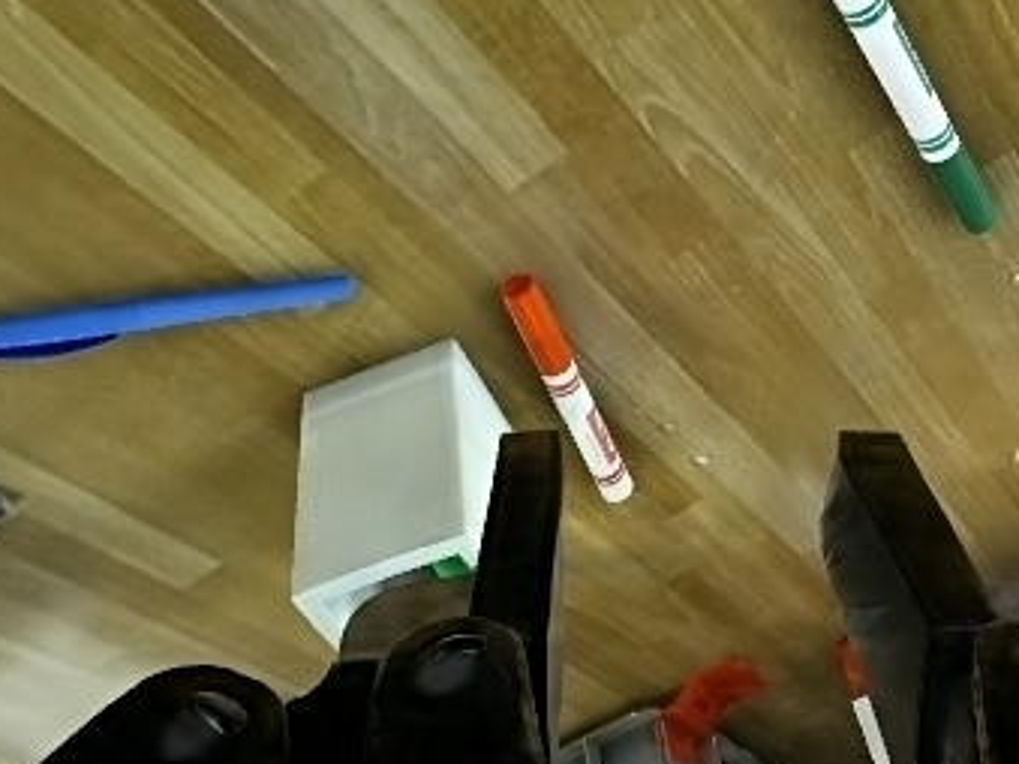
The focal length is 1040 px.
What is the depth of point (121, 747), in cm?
7.5
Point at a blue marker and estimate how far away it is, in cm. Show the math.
Pixel: (250, 296)
Edge pixels: (138, 314), (354, 288)
Size in pixels = sqrt((354 - 138)^2 + (314 - 288)^2) = 218 px
Actual size: about 7.6 cm
Distance = focal length * actual size / size in pixels = 1040 * 7.6 / 218 = 36.3 cm
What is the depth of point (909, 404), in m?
0.495
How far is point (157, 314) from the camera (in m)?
0.373
